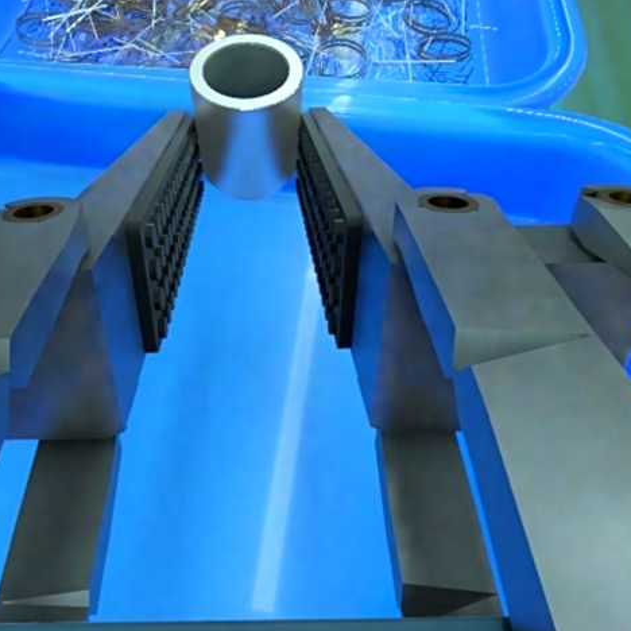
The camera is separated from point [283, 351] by seventeen centimetres.
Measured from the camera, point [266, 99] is ten centimetres away.
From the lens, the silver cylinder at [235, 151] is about eleven centimetres away.
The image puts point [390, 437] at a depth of six centimetres.
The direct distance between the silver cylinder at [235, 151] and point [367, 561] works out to eleven centimetres.
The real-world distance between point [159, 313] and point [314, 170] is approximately four centimetres.
